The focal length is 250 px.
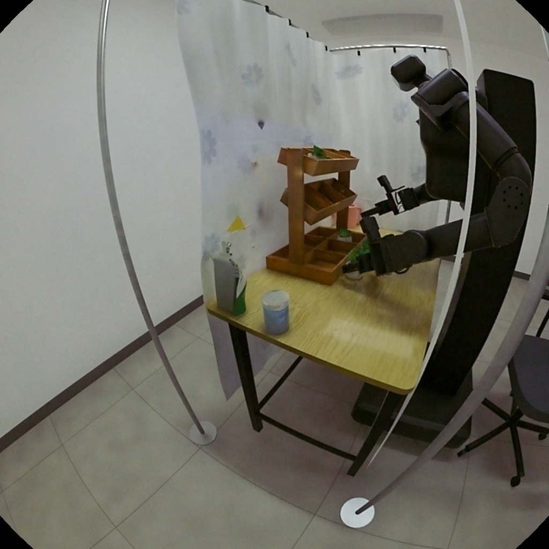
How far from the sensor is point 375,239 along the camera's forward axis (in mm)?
649

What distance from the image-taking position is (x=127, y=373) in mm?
1360

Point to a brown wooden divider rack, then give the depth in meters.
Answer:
(327,195), 0.948 meters

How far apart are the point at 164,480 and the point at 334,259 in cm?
120.7

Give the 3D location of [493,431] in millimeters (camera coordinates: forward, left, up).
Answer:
(692, -1027, -735)

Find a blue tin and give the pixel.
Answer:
(281, 317)

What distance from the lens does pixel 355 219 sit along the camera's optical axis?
1.30 meters

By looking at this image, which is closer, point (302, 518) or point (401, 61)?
point (401, 61)

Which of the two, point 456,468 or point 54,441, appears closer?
point 456,468

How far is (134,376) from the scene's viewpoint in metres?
1.34

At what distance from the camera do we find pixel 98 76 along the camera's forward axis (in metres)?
0.37

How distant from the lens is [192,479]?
0.80m

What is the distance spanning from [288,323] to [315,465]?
77.5 cm

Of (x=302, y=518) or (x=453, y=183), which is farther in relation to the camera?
(x=302, y=518)

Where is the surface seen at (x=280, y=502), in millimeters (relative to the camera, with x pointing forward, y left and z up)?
(717, -25, -915)

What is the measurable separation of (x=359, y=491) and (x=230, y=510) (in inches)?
20.86

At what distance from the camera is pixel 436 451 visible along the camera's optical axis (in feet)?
0.97

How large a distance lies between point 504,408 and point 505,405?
1.22 inches

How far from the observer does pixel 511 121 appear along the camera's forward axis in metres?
0.39
